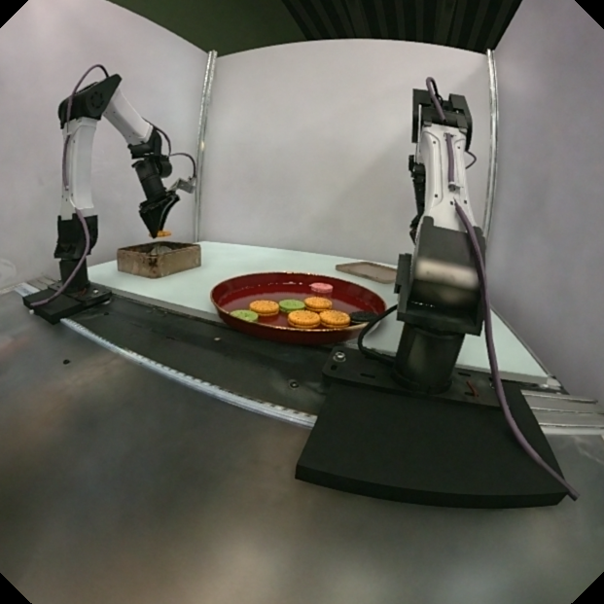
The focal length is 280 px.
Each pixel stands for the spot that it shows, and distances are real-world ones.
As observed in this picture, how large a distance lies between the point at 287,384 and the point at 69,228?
0.49 meters

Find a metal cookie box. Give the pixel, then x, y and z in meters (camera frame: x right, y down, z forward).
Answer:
(153, 270), at (-0.348, -0.072, 0.589)

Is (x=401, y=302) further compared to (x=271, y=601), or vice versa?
(x=401, y=302)

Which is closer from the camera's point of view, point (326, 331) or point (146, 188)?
point (326, 331)

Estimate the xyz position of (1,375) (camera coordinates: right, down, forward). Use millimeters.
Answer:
(-365, 91, 188)

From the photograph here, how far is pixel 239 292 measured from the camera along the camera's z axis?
1.769 ft

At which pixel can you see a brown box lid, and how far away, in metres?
(386, 274), 0.821 metres

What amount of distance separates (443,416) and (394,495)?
0.09m

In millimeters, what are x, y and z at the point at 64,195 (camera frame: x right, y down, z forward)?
(-447, -201, 365)

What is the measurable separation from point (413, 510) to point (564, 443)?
0.657ft

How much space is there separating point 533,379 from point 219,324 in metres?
0.50

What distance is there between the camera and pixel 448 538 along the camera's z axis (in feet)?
0.39

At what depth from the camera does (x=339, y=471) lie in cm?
16.1

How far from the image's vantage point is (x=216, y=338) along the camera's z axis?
0.35 meters

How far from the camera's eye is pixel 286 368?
306 mm

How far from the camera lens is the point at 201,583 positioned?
0.291 ft

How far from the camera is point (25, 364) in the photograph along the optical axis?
223mm

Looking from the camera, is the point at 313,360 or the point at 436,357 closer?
the point at 436,357

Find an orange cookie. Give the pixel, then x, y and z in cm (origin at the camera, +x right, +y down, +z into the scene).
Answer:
(269, 308), at (-5.0, 1.1, 43.3)

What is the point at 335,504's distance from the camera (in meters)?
0.15
